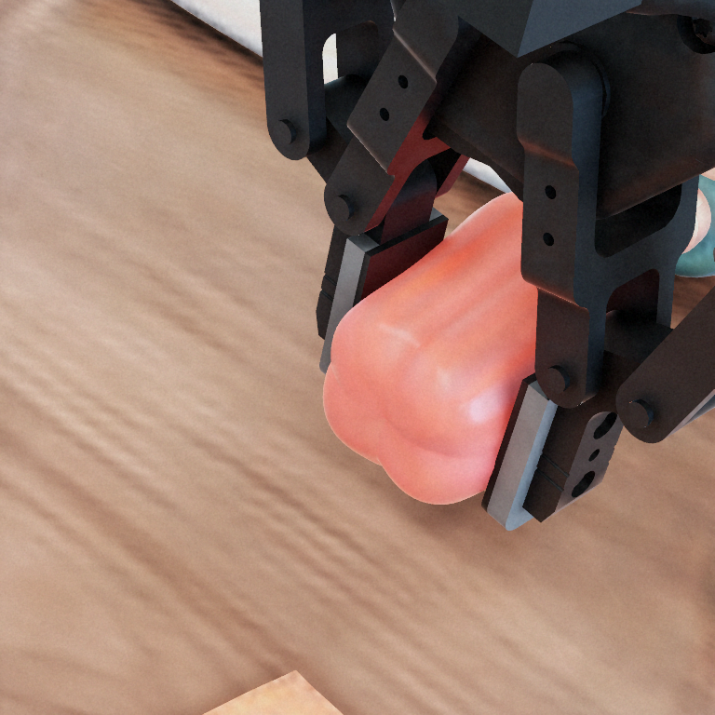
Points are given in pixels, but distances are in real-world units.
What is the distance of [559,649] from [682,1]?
0.503 feet

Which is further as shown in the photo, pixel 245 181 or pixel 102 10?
pixel 102 10

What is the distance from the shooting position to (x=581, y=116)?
35.9 cm

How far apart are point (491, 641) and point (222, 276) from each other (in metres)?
0.116

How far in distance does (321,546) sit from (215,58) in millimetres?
169

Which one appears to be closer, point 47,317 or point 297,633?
point 297,633

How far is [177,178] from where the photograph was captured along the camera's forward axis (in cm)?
52.6

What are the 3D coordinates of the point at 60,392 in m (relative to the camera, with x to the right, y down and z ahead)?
(-0.063, 0.007, 0.465)

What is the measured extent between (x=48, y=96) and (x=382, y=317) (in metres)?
0.161

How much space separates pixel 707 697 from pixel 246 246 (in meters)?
0.154

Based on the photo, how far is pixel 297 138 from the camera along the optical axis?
423mm

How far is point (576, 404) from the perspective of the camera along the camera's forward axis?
0.394 metres

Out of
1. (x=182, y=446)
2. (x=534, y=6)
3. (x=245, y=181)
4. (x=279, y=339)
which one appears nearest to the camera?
(x=534, y=6)

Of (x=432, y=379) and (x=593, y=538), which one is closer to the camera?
(x=432, y=379)

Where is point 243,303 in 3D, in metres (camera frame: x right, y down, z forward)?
(-0.026, -0.012, 0.497)

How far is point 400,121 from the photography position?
1.285 feet

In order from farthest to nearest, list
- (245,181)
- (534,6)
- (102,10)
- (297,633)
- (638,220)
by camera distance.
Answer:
(102,10), (245,181), (297,633), (638,220), (534,6)

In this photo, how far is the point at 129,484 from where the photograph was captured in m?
0.449

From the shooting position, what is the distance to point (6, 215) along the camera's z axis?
50.5 cm

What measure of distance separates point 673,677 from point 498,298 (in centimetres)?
8.5

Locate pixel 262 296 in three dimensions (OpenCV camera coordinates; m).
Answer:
(-0.022, -0.014, 0.500)

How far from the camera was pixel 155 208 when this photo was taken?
0.516 m

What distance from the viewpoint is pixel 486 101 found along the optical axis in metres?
0.383
